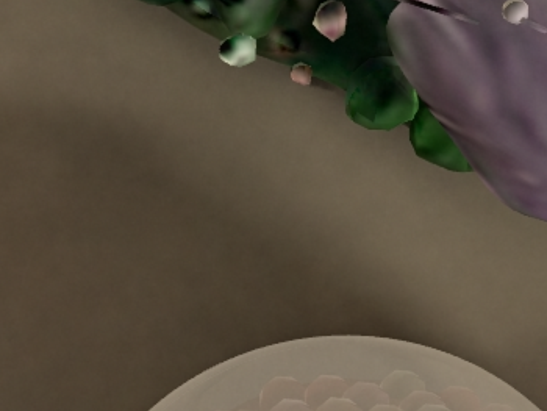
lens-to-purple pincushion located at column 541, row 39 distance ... 14.6 centimetres
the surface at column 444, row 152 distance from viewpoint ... 18.0 centimetres
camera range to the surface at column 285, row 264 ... 19.7 centimetres
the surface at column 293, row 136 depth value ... 19.3 centimetres
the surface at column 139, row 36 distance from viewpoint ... 18.9 centimetres
